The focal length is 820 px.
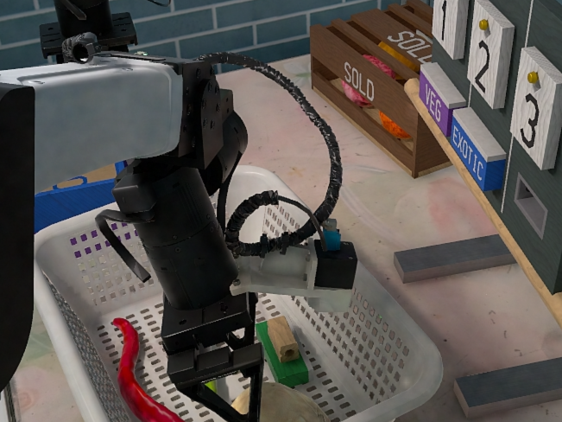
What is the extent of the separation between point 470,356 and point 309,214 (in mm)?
305

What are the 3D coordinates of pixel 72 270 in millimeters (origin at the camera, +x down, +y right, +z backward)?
(58, -203, -807)

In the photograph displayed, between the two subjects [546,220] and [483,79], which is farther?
[483,79]

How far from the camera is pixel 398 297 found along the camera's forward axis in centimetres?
84.7

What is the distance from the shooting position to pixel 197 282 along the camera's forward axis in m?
0.584

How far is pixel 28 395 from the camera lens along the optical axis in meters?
0.770

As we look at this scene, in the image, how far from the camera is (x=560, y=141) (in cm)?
55.1

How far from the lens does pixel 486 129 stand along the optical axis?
670 mm

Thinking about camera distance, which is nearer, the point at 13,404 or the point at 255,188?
the point at 13,404

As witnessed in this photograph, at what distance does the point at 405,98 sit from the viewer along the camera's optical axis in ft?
3.186

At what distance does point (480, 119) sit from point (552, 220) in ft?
0.437

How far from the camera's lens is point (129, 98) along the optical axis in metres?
0.451

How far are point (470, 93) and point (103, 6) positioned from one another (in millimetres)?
412

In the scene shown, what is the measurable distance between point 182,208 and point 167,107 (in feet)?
0.315

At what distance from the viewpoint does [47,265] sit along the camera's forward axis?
0.781 metres

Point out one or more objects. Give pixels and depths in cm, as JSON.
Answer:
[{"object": "veg label", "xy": [438, 92], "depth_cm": 72.5}, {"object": "tile", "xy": [452, 18], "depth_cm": 67.8}, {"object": "green rectangular block", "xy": [283, 346], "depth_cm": 74.6}]

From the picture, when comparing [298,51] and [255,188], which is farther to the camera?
[298,51]

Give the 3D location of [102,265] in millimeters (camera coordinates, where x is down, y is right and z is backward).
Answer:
(54, -178, -822)
